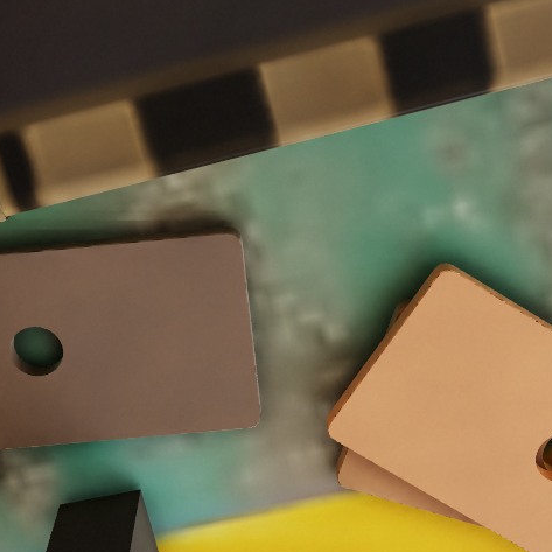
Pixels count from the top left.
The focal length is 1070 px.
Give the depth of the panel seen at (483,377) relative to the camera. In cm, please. ~51cm
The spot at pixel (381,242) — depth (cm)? ~50cm
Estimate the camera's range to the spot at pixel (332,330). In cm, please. ~52cm
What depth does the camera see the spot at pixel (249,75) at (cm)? ~22cm
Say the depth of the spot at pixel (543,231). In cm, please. ~50cm
